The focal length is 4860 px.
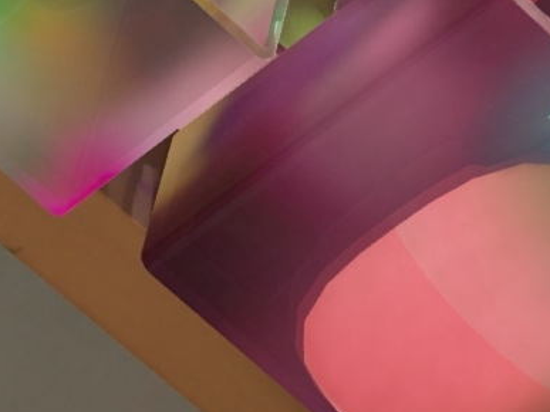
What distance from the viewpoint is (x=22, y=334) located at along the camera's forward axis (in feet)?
3.563

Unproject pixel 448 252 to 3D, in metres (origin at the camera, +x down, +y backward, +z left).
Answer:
(0.009, -0.926, -0.033)

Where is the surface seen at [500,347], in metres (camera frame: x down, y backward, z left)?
(0.027, -0.933, -0.043)

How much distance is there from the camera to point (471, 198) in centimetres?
92.2

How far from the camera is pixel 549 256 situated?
0.921m

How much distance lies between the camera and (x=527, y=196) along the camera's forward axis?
3.011ft

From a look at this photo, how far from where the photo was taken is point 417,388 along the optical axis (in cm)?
94.3

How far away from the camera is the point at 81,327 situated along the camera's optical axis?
1.082m

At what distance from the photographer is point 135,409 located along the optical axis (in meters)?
1.094

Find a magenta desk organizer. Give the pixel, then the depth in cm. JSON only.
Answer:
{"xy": [437, 255], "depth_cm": 92.7}

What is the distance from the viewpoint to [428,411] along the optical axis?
37.28 inches
